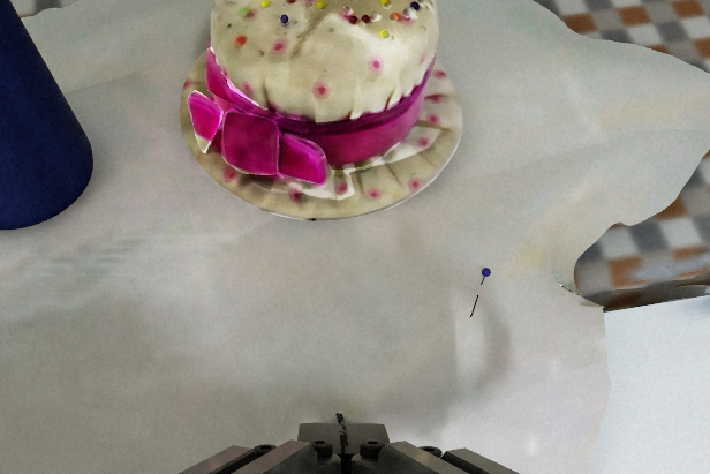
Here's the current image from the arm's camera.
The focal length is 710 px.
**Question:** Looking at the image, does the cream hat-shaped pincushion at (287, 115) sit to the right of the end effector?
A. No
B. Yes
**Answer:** A

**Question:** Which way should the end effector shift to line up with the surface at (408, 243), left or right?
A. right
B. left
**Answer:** A

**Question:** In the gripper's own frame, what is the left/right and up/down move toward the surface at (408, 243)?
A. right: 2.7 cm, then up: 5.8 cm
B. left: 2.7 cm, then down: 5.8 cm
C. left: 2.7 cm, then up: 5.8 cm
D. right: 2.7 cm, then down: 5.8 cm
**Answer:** A

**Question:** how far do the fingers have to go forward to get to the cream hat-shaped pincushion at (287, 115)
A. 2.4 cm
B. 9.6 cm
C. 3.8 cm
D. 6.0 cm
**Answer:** C

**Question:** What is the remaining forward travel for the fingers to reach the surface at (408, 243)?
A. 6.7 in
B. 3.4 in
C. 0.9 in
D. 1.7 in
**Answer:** D

